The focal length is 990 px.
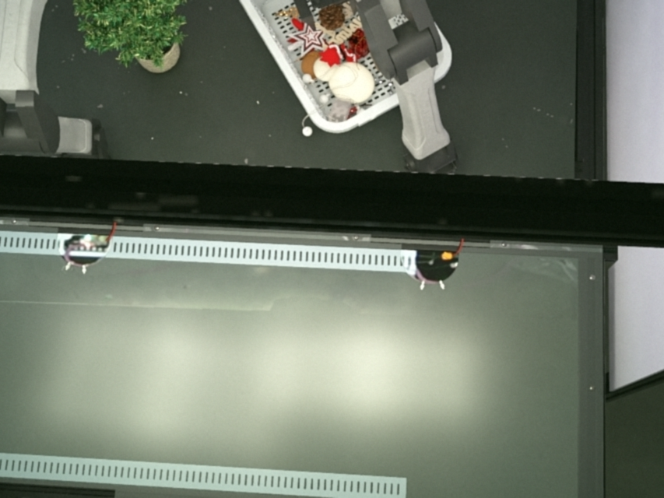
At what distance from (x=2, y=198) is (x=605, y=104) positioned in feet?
6.92

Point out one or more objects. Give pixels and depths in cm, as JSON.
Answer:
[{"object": "cream wooden ornament", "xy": [349, 32], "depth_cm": 181.5}, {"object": "snowman ornament", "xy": [318, 68], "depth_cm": 180.0}]

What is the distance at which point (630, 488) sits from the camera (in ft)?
7.74

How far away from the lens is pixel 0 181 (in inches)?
29.66

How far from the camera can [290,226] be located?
2.463 feet

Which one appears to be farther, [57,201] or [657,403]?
[657,403]

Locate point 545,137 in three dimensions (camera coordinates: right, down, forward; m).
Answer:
(0.381, -0.200, 1.775)

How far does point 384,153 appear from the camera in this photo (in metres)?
1.78

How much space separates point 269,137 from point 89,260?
39.0cm

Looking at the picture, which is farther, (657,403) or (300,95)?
(657,403)

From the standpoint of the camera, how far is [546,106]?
1788mm

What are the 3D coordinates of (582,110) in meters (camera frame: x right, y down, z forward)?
(0.454, -0.251, 1.798)

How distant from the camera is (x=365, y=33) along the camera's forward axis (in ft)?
4.70

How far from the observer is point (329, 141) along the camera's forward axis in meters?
1.79

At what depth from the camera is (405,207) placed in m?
0.72

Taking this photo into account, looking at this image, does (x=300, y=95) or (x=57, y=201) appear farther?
(x=300, y=95)

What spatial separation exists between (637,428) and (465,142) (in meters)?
1.00

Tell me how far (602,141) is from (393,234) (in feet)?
3.79
